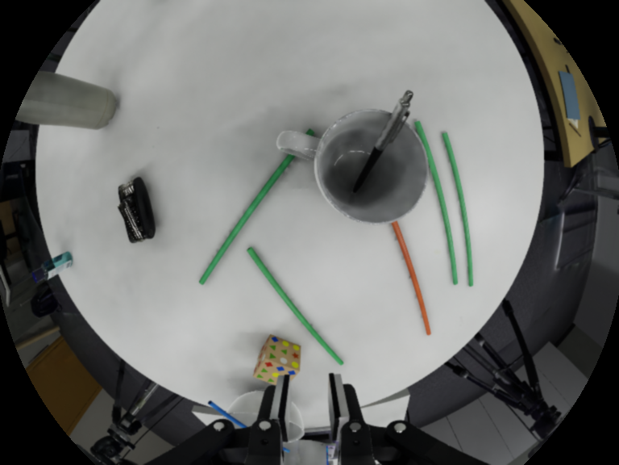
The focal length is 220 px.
The photo places pixel (98, 323) at a depth of 32 centimetres.
From the lens, the pen near (397, 115) is about 13 centimetres away.
In this image, the depth of the green straw near (237, 228) is roughly 25 centimetres.
The camera sees the patterned cube near (278, 363) at a depth of 26 centimetres.
Depth comparison of pixel (192, 390) and pixel (354, 234): the farther is pixel (192, 390).
Going straight from pixel (224, 349) to the pen near (397, 115) covers 40 centimetres.
The direct distance between the small teal bottle near (64, 261) and the green straw near (237, 228) works out to 45 centimetres.
In camera coordinates, pixel (129, 77) has a depth of 20 centimetres.
